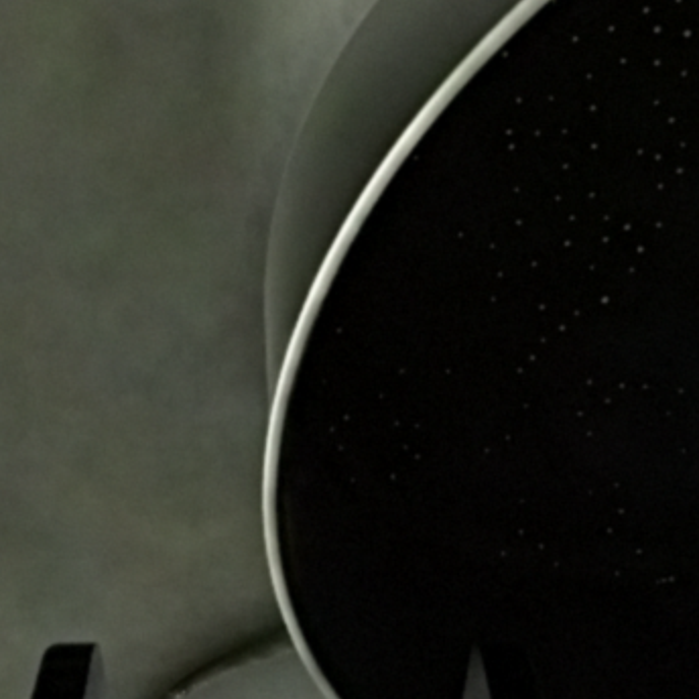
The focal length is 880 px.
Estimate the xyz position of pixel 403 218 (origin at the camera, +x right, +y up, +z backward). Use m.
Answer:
(0.014, 0.035, -0.248)

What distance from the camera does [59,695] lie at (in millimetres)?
102

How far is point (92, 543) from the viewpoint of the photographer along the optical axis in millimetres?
294

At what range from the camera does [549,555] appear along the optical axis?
300 mm

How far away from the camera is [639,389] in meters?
0.280

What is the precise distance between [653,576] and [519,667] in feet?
0.682

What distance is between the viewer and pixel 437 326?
10.38 inches

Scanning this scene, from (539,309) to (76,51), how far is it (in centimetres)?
14.5

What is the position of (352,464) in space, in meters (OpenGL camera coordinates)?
(0.000, -0.037, -0.273)

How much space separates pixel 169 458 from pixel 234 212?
0.085 meters

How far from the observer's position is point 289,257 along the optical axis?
17.5cm

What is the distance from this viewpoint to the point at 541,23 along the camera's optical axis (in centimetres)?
22.8

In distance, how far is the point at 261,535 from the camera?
298 mm

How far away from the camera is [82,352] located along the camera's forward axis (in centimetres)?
26.0

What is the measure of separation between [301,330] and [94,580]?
20.2 cm

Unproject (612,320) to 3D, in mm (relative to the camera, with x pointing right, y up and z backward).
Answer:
(76, 7, -268)

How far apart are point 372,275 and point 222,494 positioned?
9.2cm

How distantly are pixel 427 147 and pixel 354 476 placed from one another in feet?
0.328
